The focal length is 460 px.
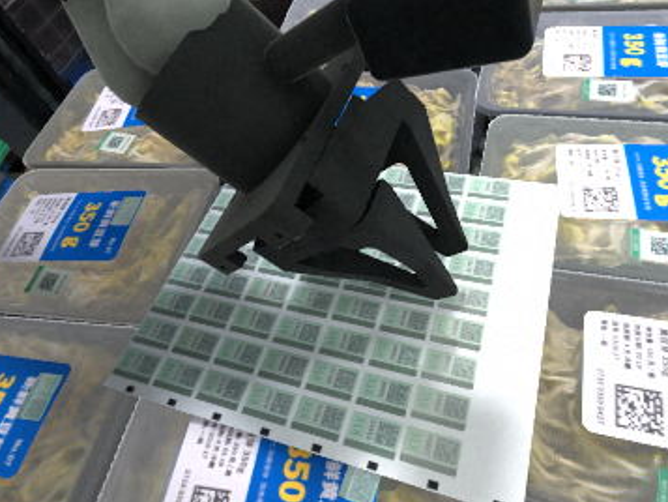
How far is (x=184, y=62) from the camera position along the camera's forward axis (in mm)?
144

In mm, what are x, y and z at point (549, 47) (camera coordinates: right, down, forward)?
(163, -154, 340)

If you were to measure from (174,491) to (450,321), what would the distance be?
6.10 inches

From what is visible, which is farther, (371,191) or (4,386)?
(4,386)

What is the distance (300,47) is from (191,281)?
7.19 inches

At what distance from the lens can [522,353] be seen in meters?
0.216

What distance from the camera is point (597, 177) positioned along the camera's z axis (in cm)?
27.0

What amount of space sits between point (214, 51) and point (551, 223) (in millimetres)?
196

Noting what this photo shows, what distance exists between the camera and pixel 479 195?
0.898 ft

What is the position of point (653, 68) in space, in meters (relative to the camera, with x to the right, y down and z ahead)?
(0.221, -0.126, 0.304)

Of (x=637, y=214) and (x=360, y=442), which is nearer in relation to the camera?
(x=360, y=442)

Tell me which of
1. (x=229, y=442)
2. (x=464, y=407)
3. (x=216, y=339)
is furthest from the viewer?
(x=216, y=339)

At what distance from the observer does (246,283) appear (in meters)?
0.276

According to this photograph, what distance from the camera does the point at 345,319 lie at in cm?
24.8

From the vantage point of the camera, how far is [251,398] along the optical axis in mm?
236

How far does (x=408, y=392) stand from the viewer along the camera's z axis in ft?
0.717

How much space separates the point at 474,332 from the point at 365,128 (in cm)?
11.9
